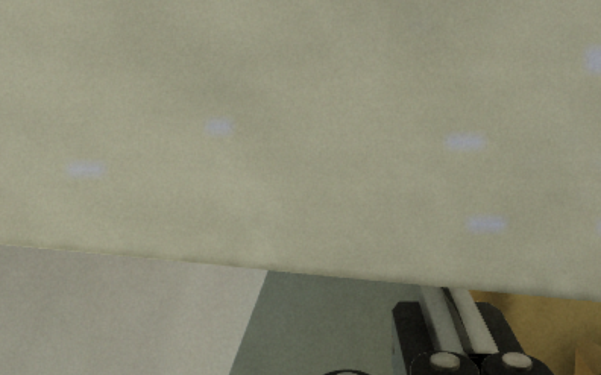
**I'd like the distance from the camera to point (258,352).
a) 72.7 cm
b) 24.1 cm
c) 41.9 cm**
b

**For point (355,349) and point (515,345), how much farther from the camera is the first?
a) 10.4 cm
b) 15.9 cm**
a

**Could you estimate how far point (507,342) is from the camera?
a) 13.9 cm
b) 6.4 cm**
a

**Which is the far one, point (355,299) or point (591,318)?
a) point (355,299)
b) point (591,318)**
a

